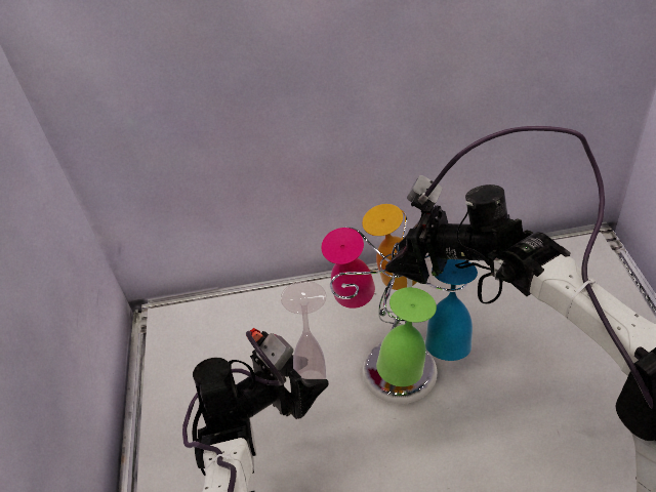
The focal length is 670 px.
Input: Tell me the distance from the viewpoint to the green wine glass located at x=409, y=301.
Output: ~109.3 cm
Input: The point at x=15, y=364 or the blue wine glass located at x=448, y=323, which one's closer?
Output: The point at x=15, y=364
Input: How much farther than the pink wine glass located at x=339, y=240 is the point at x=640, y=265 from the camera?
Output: ~40.4 cm
